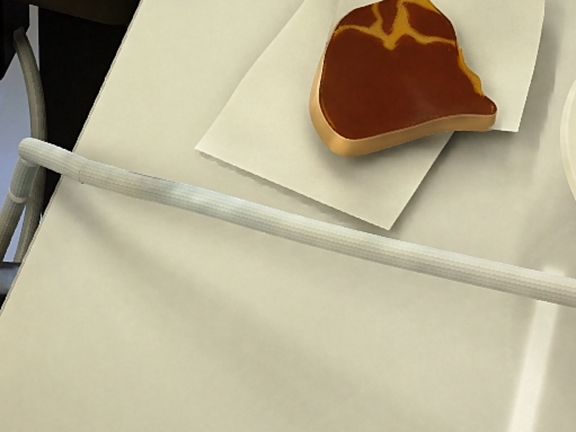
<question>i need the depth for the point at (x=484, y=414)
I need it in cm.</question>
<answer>60.8 centimetres.</answer>
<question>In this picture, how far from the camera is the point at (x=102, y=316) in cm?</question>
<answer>62.1 centimetres.</answer>
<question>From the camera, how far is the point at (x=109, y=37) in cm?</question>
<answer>118.2 centimetres.</answer>
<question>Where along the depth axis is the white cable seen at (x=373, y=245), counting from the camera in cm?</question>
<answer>57.9 centimetres.</answer>
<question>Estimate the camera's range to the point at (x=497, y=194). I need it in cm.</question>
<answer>67.3 centimetres.</answer>
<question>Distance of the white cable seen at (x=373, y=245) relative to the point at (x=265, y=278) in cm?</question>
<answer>6.9 centimetres.</answer>
